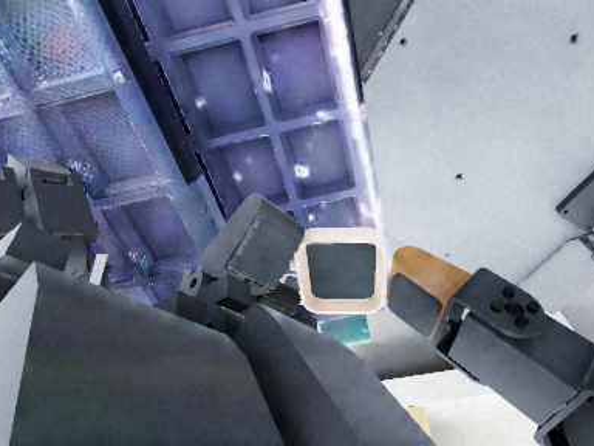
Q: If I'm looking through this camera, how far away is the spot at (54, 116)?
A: About 260 millimeters
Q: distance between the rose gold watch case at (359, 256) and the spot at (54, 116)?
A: About 237 millimeters
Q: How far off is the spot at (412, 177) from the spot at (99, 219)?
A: About 443 millimeters
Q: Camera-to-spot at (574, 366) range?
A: About 99 millimeters
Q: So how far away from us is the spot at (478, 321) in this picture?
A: About 112 millimeters
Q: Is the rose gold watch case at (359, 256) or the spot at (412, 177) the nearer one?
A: The rose gold watch case at (359, 256)
